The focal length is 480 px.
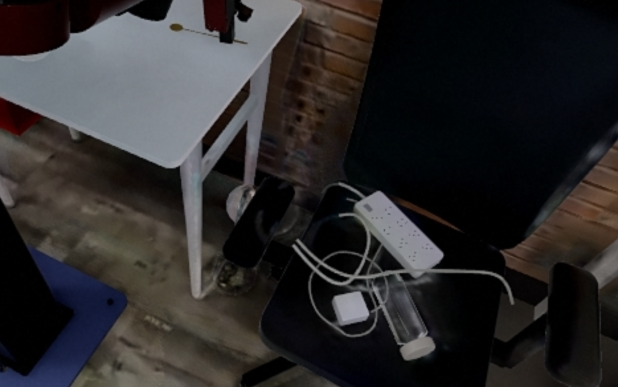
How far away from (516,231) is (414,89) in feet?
1.31

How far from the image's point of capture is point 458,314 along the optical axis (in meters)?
1.06

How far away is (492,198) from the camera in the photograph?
1112 millimetres

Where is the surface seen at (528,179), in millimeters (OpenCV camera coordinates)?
(458, -31, 1046)

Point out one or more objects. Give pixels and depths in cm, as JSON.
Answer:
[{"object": "white power strip", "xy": [418, 248], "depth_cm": 111.9}, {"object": "clear bottle", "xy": [397, 304], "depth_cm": 98.9}, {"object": "white charger plug", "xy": [351, 305], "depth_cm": 100.3}]

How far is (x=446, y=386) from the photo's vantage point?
96.5cm

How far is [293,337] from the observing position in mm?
967

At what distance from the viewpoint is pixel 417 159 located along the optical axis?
3.746 feet

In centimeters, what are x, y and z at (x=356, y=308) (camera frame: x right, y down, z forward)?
(9.6, 23.4, 100.1)

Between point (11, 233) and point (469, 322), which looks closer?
point (11, 233)

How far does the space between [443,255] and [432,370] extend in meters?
0.28

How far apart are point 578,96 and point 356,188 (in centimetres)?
51.5

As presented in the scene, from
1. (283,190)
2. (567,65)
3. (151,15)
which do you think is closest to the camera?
(151,15)

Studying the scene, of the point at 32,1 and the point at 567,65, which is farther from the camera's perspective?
the point at 567,65

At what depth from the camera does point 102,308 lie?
53.11 inches

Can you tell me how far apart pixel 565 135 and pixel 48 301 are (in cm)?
126.0

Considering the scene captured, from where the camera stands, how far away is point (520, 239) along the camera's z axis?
44.19 inches

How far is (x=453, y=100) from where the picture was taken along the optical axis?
1038 mm
